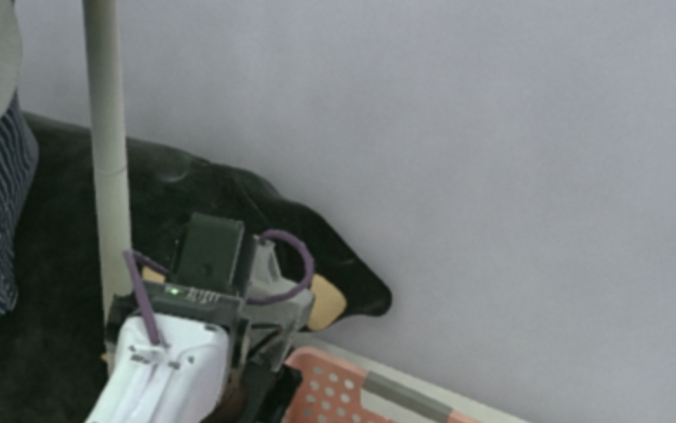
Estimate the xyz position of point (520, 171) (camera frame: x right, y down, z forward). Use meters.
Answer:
(0.153, -0.034, 1.148)

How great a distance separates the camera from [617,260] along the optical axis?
115.5 centimetres

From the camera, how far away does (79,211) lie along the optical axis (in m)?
1.120

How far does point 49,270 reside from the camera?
3.576 feet

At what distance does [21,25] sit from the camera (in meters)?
1.284

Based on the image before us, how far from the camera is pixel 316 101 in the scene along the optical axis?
1194mm

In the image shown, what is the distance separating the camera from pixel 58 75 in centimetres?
129.9

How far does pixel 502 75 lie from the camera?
3.628ft

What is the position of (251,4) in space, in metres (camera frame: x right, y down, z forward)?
(-0.073, -0.176, 1.168)

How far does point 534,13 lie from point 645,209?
19.0cm

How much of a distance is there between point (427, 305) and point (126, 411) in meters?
0.576

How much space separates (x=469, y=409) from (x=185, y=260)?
0.451 metres

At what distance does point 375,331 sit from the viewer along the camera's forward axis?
1.309m

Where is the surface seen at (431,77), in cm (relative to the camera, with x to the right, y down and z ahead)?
(7.7, -11.1, 113.4)

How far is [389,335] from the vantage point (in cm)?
130.4
